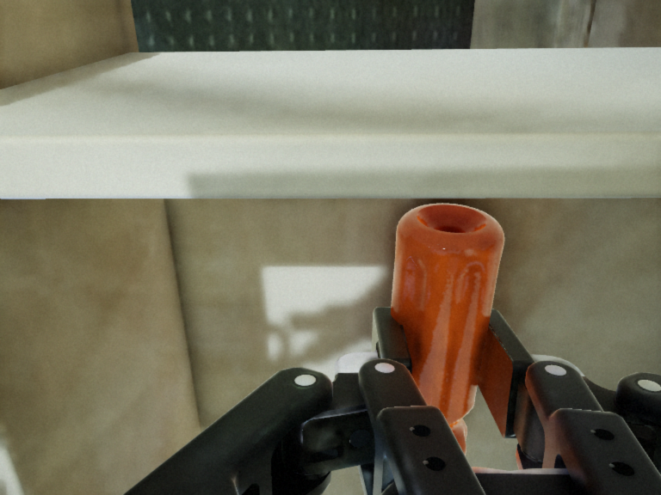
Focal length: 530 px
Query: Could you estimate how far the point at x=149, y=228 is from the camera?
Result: About 15.5 centimeters.
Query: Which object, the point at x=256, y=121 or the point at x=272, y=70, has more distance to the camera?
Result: I think the point at x=272, y=70.
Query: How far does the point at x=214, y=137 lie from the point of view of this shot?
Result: Somewhere near 6.5 centimeters.
